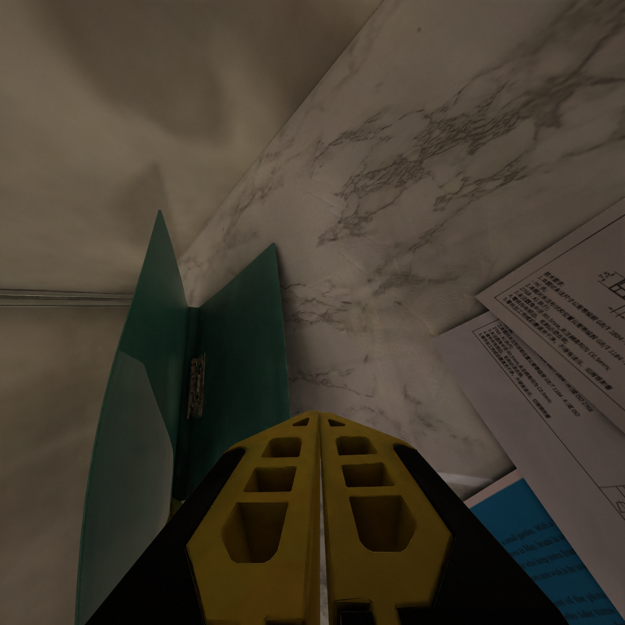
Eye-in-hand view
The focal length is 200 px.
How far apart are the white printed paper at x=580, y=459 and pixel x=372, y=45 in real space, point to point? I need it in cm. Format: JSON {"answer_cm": 36.3}
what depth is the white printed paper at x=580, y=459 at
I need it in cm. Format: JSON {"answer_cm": 11.7}
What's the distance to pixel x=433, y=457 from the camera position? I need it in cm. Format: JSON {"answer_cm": 16.7}
